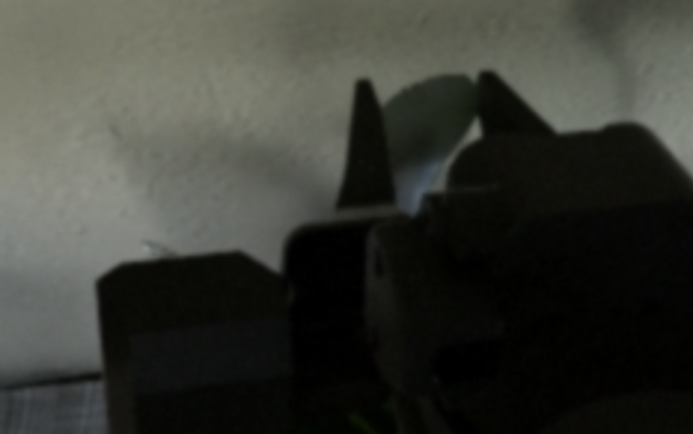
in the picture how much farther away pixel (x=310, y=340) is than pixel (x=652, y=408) 115 mm
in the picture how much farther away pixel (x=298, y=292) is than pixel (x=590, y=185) 61 mm
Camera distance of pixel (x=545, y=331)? 243 mm
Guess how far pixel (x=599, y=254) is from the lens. 236 mm
